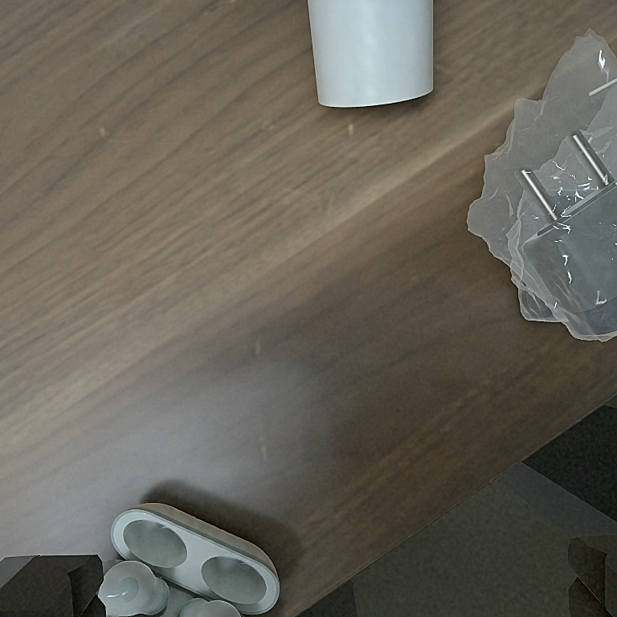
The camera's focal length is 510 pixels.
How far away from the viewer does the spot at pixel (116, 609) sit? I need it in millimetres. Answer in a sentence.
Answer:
The camera's distance to the spot at pixel (116, 609) comes out to 156 mm.
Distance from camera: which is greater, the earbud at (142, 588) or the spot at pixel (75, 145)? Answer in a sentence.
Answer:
Between the spot at pixel (75, 145) and the earbud at (142, 588), the one that lies farther from the camera is the spot at pixel (75, 145).
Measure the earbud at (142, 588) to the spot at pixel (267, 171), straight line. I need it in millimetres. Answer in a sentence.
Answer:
The estimated distance from the spot at pixel (267, 171) to the earbud at (142, 588) is 147 mm.
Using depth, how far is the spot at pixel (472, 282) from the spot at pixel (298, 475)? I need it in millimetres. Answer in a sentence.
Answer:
As the crow flies, the spot at pixel (472, 282) to the spot at pixel (298, 475) is 95 mm.
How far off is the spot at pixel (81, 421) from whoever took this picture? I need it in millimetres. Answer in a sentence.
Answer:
Relative to the camera, the spot at pixel (81, 421) sits at a depth of 188 mm.
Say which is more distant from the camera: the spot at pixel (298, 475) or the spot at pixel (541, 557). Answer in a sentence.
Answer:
Between the spot at pixel (298, 475) and the spot at pixel (541, 557), the object deeper in the scene is the spot at pixel (541, 557).
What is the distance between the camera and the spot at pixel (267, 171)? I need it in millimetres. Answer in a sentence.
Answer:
The picture puts the spot at pixel (267, 171) at a depth of 191 mm.
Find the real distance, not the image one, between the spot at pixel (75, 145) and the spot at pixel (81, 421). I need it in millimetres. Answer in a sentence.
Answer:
The spot at pixel (75, 145) and the spot at pixel (81, 421) are 103 mm apart.
